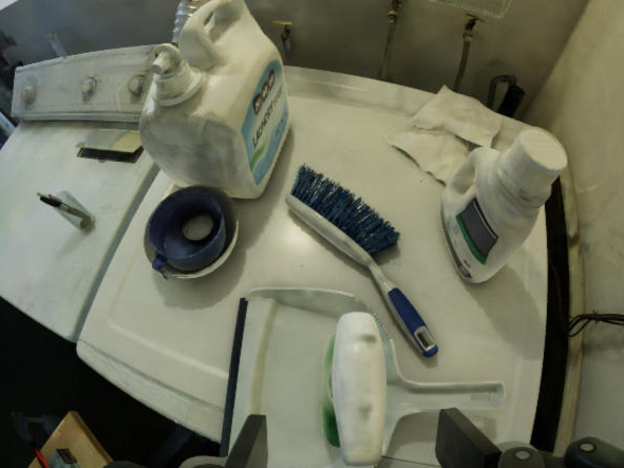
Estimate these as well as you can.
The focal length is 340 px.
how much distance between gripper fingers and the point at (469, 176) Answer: 39.0 cm
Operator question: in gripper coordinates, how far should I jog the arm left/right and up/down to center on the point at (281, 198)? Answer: 7.0 cm to the left; 16.6 cm up
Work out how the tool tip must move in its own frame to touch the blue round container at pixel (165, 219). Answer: 23.6 cm to the left; 12.8 cm up; 33.4 cm forward
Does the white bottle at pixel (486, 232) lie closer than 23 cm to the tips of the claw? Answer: No
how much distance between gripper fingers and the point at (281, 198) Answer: 43.1 cm
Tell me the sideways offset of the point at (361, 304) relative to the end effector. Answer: 3.9 cm to the right
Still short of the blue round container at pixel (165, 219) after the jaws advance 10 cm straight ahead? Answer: Yes
